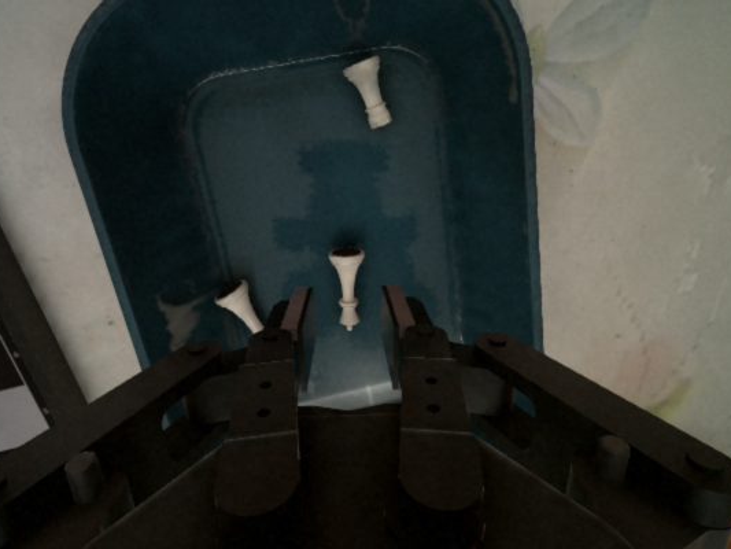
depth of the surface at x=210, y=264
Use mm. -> Around 218 mm.
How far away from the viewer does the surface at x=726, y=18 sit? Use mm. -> Around 205 mm.
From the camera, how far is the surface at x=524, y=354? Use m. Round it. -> Around 0.11 m.
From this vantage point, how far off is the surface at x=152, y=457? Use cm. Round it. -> Around 9 cm.
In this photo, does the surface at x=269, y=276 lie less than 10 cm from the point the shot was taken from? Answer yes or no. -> No.
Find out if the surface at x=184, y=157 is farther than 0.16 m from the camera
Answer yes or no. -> Yes.
